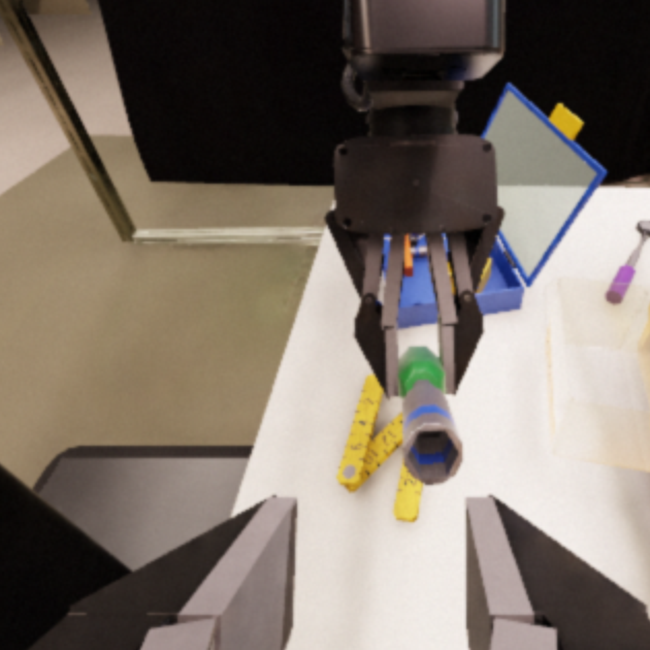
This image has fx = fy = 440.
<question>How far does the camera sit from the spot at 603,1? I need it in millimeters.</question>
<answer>1040 millimeters</answer>
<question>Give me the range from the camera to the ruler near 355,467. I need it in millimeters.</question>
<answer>371 millimeters</answer>
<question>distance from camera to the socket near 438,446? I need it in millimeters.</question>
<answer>170 millimeters</answer>
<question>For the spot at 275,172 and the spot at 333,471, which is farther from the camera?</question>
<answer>the spot at 275,172</answer>
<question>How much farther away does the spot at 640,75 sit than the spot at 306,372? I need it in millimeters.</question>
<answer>737 millimeters</answer>
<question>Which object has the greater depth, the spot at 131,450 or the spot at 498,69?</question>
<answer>the spot at 498,69</answer>
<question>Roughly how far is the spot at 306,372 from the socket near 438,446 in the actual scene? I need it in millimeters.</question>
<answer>291 millimeters</answer>
